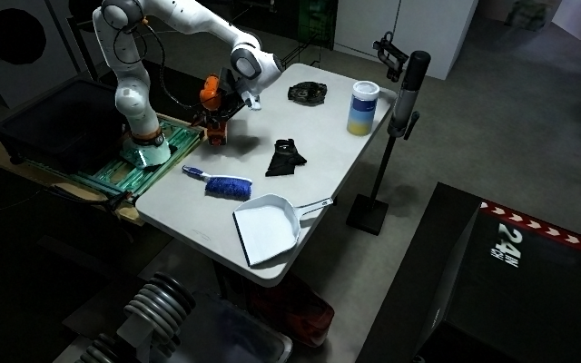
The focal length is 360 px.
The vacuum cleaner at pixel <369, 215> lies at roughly 2.31 m from the camera.
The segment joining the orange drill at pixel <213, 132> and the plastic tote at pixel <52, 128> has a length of 0.70 m.
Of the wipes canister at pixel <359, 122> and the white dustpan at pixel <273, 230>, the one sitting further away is the wipes canister.
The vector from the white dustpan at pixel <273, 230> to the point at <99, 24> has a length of 0.87 m.
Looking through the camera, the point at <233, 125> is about 1.62 m away.
